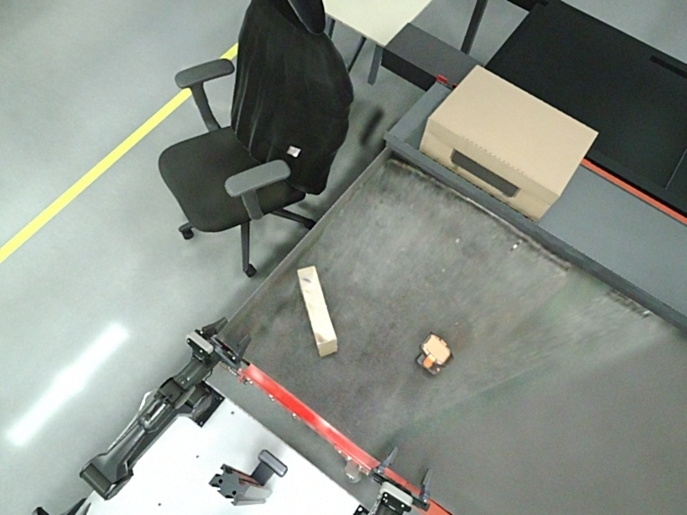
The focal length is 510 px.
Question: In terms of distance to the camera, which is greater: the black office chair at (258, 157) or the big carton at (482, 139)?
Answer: The black office chair

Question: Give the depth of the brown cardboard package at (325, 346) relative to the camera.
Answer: Approx. 4.8ft

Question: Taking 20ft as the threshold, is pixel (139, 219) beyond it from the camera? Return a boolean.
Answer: False

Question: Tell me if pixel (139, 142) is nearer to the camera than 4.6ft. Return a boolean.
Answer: False

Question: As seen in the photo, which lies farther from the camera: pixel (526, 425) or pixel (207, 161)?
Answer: Pixel (207, 161)

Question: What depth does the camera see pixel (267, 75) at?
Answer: Approx. 6.2ft

